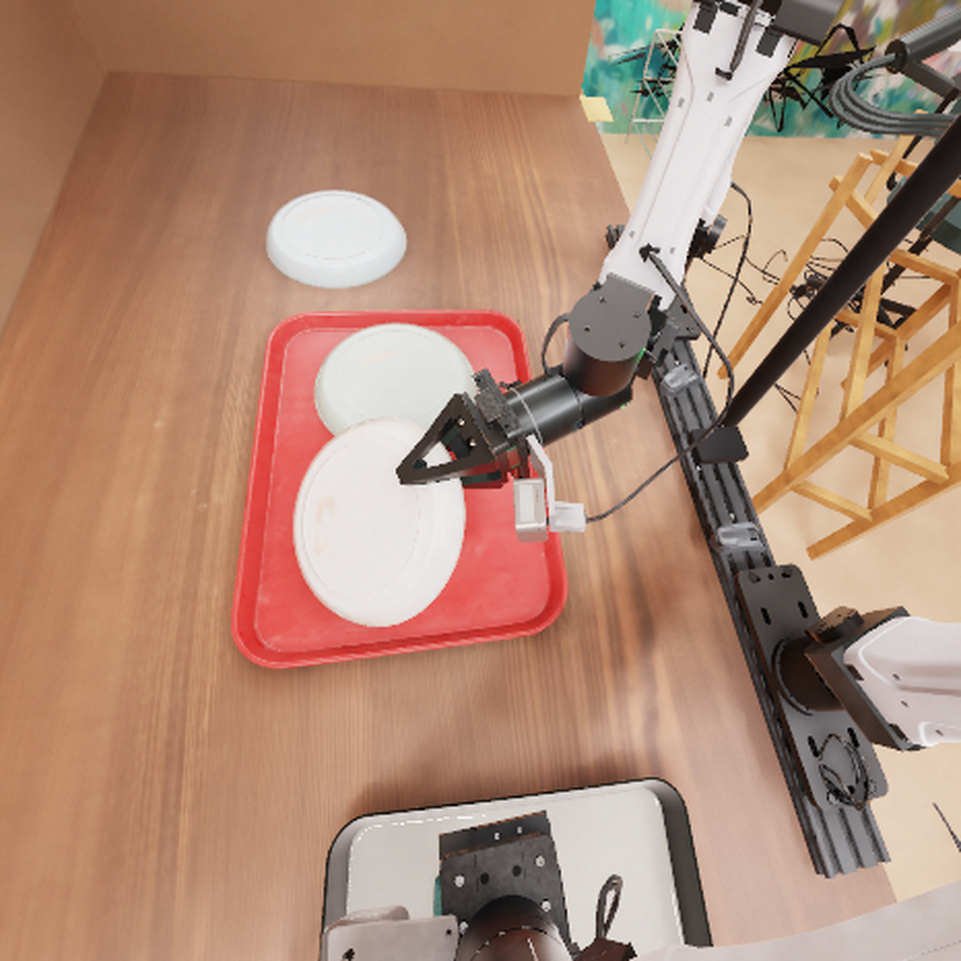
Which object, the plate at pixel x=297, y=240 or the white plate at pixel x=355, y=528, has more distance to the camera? The plate sits farther back.
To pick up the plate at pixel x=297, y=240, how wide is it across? roughly 0.176 m
